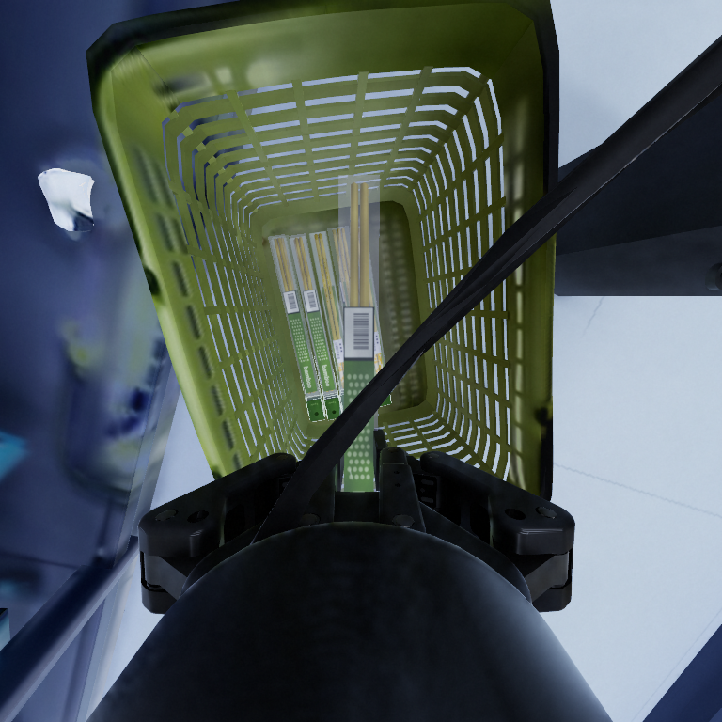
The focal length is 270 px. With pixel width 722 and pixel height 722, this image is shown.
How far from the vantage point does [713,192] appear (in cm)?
19.4

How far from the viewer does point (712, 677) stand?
2.371 ft

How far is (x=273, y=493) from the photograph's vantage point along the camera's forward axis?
11.9cm

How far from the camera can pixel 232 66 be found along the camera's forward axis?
0.176 m

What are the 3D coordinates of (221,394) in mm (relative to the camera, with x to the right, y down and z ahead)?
(-122, 29, 234)

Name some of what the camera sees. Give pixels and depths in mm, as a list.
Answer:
- green chopstick pack [359,317]: 163 mm
- green plastic basket [309,40]: 170 mm
- small white scrap [63,185]: 241 mm

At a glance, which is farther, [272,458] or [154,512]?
[272,458]

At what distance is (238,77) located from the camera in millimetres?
184

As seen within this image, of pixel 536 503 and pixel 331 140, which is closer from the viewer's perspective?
pixel 536 503

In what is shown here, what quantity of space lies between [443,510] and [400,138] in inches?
12.92

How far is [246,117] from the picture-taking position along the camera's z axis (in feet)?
0.709

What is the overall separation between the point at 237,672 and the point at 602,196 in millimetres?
424

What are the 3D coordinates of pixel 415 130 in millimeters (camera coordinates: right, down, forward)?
(53, -226, 262)

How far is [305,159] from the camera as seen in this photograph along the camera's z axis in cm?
27.7

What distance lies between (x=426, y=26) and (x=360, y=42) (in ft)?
0.142

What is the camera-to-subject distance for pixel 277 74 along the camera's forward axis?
187 mm

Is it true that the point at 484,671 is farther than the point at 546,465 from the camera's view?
No

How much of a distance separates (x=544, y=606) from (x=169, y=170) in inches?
12.82
